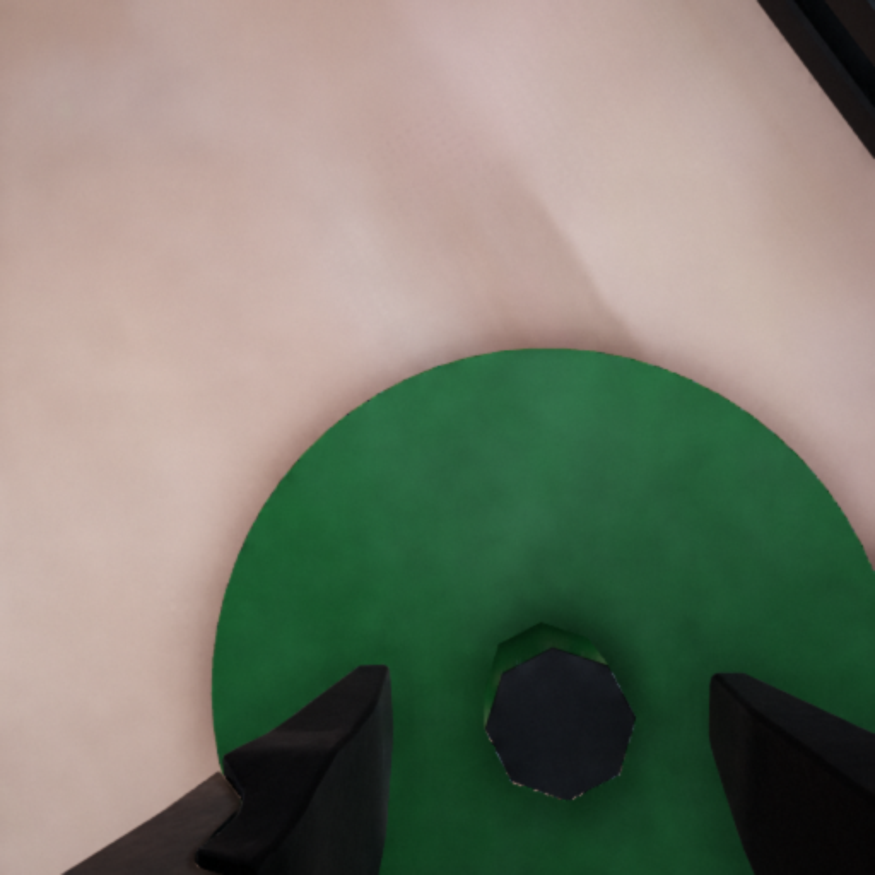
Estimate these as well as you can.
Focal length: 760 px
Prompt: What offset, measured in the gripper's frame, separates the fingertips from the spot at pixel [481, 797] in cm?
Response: Left by 1.1 cm / down by 1.9 cm / forward by 1.0 cm

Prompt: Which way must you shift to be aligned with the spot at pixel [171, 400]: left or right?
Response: Left

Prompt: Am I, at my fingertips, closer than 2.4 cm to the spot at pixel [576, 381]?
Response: Nope

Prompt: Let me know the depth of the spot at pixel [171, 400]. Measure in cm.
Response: 13.3 cm

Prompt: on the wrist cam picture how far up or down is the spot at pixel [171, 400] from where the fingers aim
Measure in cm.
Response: Up by 3.9 cm

